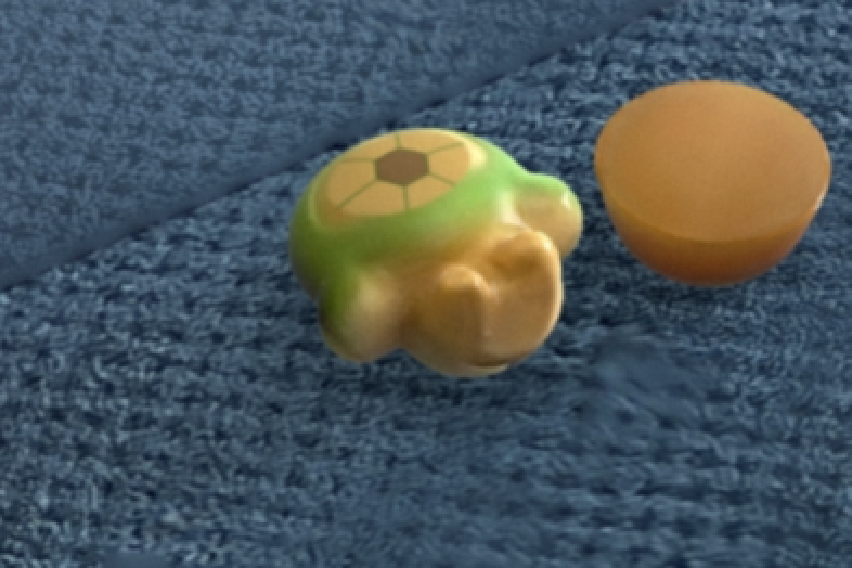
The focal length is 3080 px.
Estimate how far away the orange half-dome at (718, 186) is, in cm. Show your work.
Actual size ≈ 4.0 cm
Edge pixels: (602, 128), (805, 229)
Size in the image = √((805 − 602)² + (229 − 128)²) = 227 px
Depth = focal length × actual size ÷ size in the image = 3080 × 4.0 ÷ 227 = 54.3 cm
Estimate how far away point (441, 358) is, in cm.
50.6
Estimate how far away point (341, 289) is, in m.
0.506
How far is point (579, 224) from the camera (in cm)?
52.1
